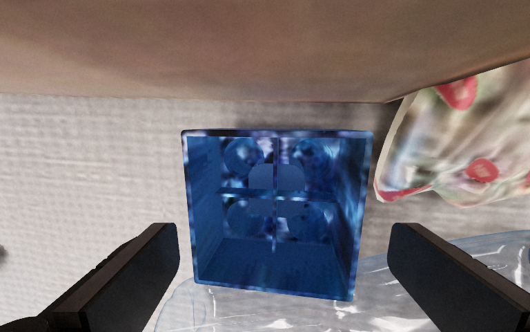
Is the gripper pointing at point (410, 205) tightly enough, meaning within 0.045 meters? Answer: Nope
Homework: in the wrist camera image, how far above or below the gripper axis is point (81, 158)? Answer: Up by 0.023 meters
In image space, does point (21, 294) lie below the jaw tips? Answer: Yep
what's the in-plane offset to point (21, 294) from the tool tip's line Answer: Left by 0.238 meters / down by 0.111 meters
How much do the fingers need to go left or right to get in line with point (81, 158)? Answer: Left by 0.141 meters
